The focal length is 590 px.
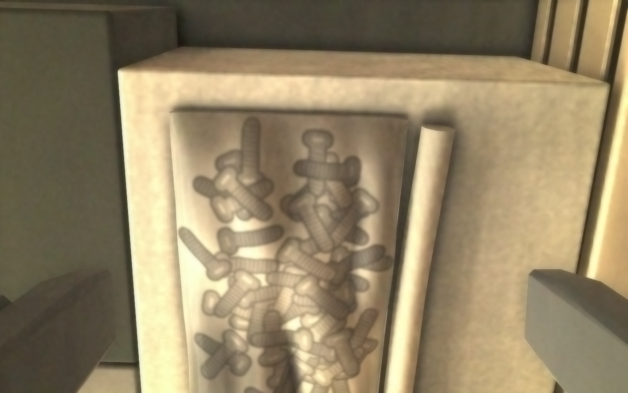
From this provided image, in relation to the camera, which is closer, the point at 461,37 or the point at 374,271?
the point at 374,271

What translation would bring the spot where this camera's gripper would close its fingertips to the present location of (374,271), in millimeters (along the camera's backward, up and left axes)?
(-31, 3, -14)

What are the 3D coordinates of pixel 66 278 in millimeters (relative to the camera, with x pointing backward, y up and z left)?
(-105, -14, 44)

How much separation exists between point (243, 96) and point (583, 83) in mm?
81

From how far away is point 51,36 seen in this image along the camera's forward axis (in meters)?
0.139

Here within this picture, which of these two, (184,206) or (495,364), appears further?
(495,364)

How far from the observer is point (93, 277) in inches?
4.22

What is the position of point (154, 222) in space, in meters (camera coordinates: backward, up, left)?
(-0.153, -0.007, 0.041)

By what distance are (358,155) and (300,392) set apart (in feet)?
0.215

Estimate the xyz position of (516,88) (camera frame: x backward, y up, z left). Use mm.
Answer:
(-142, 26, -48)

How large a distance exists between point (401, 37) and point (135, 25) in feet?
0.303

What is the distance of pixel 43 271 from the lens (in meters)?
0.158

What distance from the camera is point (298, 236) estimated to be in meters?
0.143

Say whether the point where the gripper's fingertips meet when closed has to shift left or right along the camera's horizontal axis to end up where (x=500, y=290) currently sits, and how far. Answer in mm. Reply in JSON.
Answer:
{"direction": "right", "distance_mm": 48}

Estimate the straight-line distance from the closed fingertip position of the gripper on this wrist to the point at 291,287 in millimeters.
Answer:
31

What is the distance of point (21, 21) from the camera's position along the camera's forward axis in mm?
138

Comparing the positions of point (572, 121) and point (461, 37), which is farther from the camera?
point (461, 37)

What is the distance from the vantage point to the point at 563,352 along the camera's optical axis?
0.099 m

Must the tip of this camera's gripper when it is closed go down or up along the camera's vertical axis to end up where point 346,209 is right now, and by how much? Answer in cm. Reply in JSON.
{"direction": "up", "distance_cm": 1.8}

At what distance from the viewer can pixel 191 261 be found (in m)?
0.147

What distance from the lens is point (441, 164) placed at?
0.139 metres

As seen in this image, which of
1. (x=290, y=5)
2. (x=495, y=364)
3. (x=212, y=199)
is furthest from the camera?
(x=290, y=5)

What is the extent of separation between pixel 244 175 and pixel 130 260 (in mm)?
44

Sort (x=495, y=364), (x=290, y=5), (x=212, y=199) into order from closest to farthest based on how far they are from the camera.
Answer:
(x=212, y=199)
(x=495, y=364)
(x=290, y=5)

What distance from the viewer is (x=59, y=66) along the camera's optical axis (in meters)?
0.141

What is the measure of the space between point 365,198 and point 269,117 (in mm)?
30

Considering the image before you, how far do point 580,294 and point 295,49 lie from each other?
0.139m
